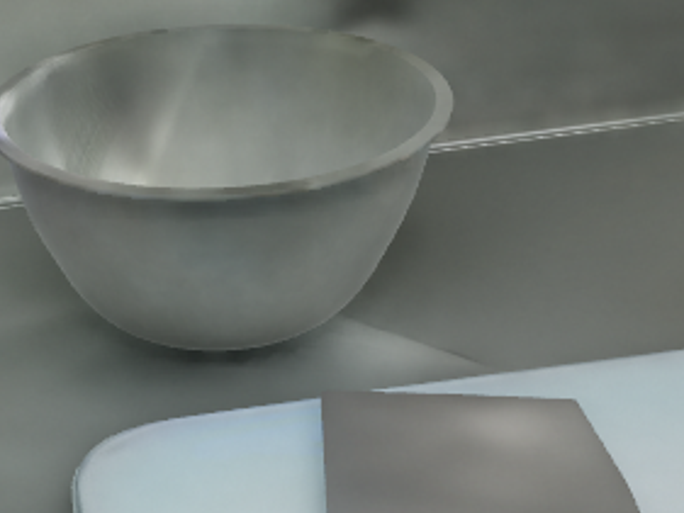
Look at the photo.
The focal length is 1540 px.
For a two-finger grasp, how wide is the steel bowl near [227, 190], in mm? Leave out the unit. 135
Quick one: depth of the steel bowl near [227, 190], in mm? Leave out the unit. 482
